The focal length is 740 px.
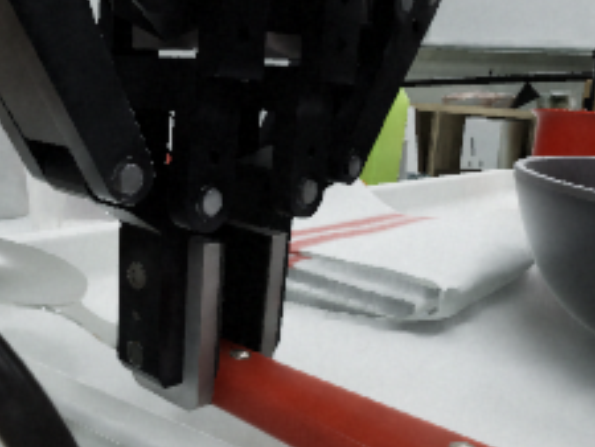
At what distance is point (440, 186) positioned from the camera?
584mm

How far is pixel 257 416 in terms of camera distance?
0.14 meters

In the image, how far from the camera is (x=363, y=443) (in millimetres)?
124

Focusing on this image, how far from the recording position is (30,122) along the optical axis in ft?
0.39

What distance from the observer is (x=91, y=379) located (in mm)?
198

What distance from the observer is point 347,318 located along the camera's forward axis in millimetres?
277

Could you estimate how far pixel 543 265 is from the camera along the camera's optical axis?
0.926 feet

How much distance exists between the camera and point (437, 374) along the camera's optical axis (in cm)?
23.0

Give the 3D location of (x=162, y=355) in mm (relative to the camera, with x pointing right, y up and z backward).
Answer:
(-26, -26, -140)

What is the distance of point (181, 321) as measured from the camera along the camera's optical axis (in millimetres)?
142

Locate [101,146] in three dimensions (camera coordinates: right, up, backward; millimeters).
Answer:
(-31, 12, -113)

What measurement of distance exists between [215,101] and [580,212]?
149mm

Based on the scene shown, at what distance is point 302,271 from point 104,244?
0.268ft

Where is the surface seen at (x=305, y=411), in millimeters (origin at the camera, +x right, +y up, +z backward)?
(1, -34, -133)
